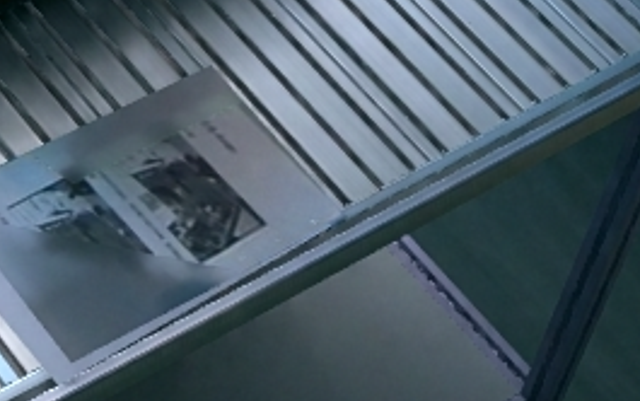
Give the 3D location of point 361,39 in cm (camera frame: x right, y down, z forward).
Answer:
(4.1, -16.0, 210.8)

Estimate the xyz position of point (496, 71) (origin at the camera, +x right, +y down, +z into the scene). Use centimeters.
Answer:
(17.5, -12.8, 210.8)

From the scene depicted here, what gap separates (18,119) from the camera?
1.980 m

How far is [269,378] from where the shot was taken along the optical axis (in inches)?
104.85

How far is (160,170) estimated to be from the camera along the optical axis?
1965 millimetres

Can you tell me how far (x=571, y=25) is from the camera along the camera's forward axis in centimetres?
216.4

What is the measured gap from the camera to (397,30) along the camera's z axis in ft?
6.965

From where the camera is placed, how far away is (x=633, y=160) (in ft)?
7.643

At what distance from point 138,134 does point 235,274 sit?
181 mm

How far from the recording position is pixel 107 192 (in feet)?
6.365

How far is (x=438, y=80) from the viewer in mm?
2089
